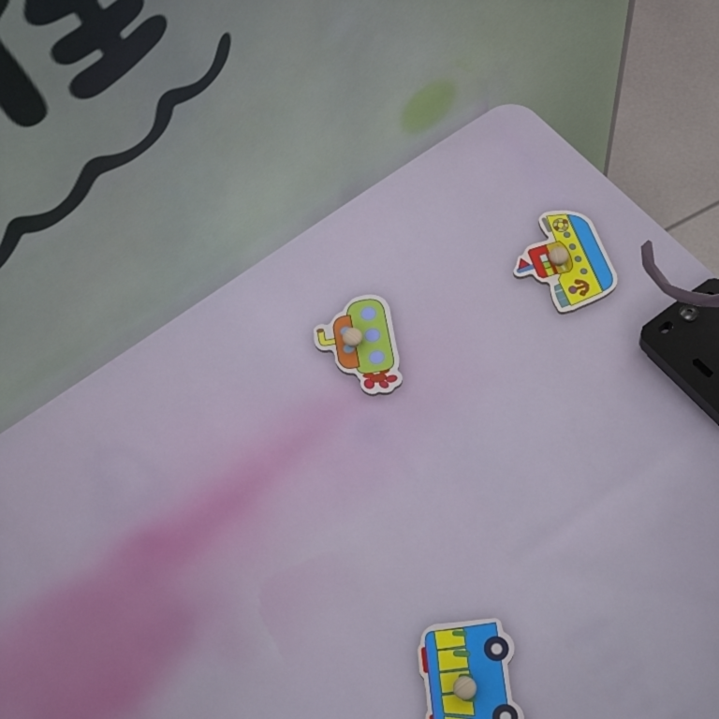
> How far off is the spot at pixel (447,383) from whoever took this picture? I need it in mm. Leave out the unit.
803
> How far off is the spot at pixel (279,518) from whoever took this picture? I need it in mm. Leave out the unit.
765
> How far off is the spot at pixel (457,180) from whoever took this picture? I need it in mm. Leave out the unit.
882
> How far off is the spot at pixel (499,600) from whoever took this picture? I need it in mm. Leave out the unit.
730
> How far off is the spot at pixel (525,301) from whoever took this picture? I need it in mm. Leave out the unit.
829
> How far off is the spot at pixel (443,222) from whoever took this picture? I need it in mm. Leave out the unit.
865
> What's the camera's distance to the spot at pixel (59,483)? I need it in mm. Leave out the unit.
787
